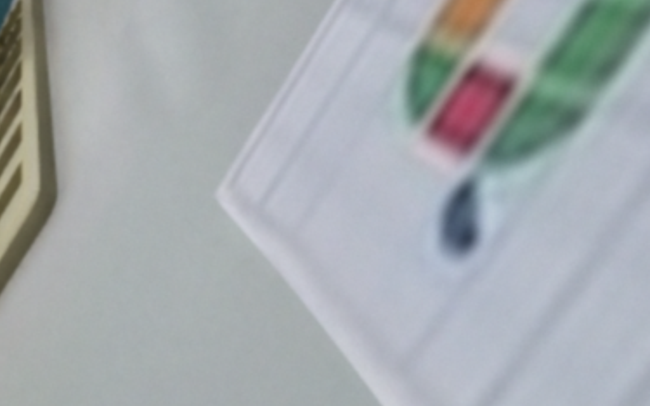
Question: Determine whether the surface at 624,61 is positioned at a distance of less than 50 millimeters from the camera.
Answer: No.

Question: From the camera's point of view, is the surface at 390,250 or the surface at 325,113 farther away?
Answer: The surface at 325,113.

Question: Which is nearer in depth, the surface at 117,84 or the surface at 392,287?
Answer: The surface at 392,287.

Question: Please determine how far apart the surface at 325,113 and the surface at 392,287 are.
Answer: Approximately 34 millimeters.

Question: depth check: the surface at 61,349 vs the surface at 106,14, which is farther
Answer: The surface at 106,14.

